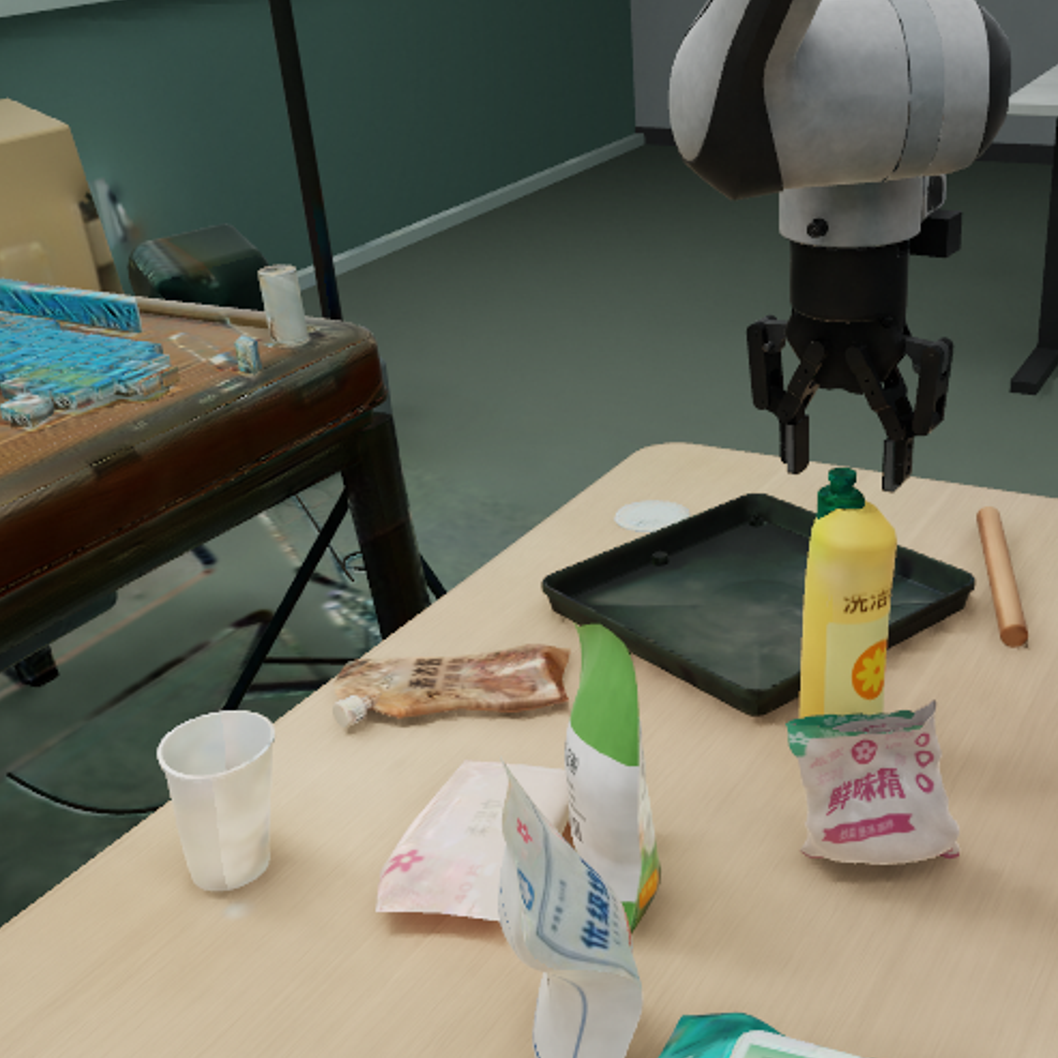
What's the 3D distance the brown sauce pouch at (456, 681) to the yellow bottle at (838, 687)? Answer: 327 millimetres
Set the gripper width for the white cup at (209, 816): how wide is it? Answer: 63 millimetres
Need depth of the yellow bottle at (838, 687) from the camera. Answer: 1043 millimetres
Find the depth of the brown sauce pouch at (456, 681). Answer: 1191 millimetres
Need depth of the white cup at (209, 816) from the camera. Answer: 956 millimetres
